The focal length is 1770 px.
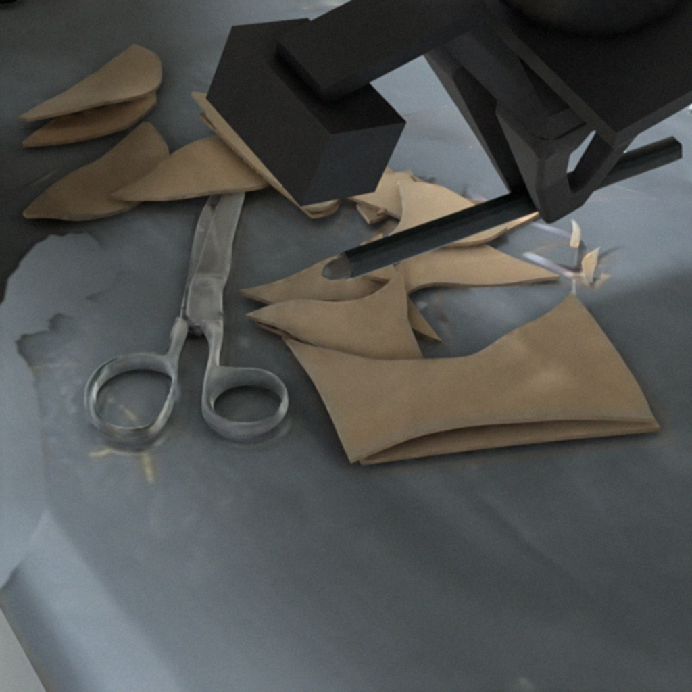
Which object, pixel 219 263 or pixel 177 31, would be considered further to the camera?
pixel 177 31

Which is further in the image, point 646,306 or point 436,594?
point 646,306

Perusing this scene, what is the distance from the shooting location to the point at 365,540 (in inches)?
20.52

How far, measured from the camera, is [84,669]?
18.53 inches

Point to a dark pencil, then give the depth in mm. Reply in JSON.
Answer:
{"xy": [447, 235], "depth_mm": 513}

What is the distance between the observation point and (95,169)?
72.5 cm

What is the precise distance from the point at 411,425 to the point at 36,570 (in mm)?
127

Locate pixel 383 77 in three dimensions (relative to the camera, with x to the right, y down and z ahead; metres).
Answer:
(0.017, -0.125, 0.823)

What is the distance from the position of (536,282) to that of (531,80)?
8.25 inches

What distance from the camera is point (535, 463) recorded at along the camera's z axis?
1.830ft

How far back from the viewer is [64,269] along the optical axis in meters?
0.658

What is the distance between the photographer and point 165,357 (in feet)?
1.955

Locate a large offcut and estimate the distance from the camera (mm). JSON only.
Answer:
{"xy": [588, 367], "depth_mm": 587}

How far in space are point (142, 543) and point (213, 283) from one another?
14.7 cm

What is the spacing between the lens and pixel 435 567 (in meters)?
0.511

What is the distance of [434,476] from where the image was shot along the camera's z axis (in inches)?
21.67

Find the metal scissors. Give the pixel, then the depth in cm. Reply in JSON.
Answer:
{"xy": [203, 285], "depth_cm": 63.9}

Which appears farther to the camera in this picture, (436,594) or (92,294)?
(92,294)

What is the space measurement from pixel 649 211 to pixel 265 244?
15.7 cm

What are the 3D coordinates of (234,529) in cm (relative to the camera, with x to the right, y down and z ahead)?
(-3.3, 5.4, 52.5)
